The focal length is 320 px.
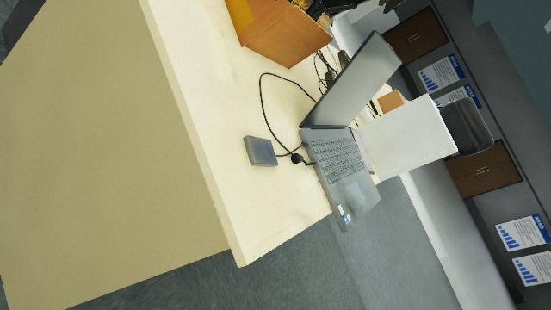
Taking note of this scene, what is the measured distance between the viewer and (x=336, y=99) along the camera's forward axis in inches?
28.73

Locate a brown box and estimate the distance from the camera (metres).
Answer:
(266,29), 0.636 metres

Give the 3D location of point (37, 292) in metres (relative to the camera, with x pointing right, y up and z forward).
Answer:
(-0.513, -0.296, 0.690)

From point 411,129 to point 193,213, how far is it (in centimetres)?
83.1

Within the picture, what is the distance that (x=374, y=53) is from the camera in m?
0.692

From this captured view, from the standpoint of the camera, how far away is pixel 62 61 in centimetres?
59.0

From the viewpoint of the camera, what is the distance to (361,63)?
67.4cm

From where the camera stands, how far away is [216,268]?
1331 mm

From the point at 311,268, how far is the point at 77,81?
5.445 feet

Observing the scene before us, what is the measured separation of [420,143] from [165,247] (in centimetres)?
85.7

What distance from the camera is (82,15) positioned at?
551mm

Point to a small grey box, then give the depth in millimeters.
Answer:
(264,158), 525 millimeters

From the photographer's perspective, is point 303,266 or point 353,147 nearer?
point 353,147

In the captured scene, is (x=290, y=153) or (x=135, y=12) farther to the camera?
(x=290, y=153)

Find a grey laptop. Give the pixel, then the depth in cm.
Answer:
(345,184), 76.7 cm

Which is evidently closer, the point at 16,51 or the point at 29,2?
the point at 16,51

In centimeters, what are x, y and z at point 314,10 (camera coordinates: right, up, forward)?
(24.2, 89.2, 198.0)

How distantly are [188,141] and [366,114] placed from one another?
0.955m

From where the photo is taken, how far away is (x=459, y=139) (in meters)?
1.194

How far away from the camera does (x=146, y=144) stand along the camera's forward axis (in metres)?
0.488
